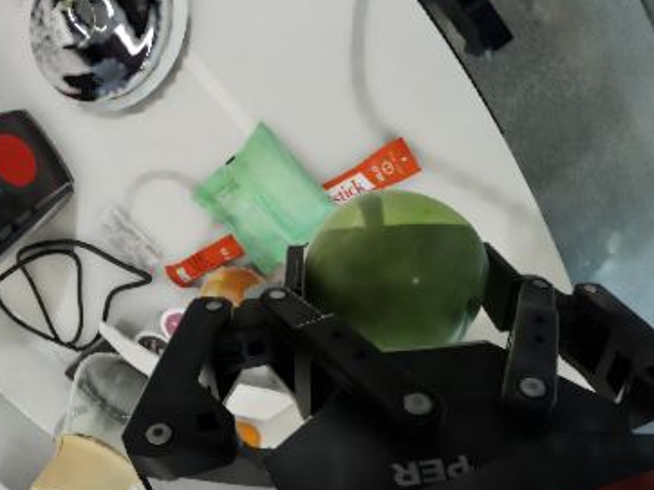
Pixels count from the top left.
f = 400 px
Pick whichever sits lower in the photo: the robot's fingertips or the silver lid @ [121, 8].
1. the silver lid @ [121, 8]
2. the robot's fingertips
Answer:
2
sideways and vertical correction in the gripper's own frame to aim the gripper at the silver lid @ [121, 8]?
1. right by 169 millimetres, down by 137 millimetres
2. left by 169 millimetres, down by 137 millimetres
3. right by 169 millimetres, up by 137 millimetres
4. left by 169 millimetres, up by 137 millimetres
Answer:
4
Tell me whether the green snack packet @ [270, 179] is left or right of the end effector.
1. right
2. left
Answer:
2
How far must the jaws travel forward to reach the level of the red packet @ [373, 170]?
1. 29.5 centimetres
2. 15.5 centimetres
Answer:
2
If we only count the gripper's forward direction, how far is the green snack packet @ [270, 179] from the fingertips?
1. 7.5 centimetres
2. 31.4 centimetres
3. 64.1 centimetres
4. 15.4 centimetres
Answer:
4
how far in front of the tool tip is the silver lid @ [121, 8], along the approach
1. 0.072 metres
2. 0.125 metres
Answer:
2
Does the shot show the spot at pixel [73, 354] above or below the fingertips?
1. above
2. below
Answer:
2
